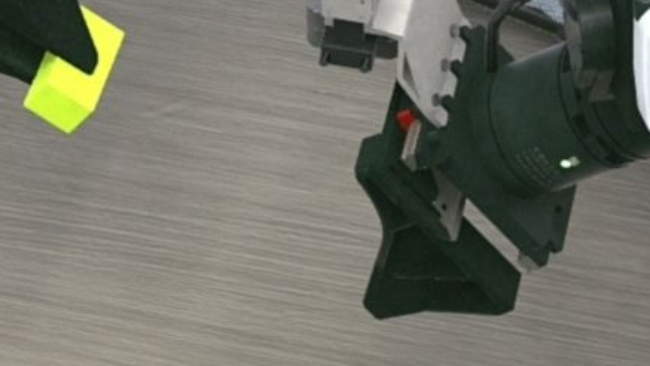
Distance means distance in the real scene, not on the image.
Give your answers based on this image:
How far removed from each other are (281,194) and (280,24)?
0.413 feet

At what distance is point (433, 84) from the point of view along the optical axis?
1558mm

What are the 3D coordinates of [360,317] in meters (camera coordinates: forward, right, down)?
(1.855, 0.018, 0.066)

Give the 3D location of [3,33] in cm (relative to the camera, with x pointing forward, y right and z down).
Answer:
(175.2, -14.9, -6.9)

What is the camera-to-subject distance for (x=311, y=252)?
74.28 inches

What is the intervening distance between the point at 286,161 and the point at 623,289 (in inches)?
7.55

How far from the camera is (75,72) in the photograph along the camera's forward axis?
1.734m

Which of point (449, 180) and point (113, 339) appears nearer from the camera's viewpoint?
point (449, 180)

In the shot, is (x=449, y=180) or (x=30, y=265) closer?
(x=449, y=180)

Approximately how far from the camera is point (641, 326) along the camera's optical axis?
1.844m

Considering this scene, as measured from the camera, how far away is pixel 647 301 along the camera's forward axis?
1856 millimetres

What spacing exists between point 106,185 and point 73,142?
0.120ft

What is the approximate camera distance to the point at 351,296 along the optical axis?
1.864 metres

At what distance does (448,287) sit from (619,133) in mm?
130

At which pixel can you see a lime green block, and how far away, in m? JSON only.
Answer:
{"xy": [54, 91], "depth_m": 1.727}

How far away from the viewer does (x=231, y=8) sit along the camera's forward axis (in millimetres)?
2014

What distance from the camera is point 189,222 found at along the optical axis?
190.4 centimetres
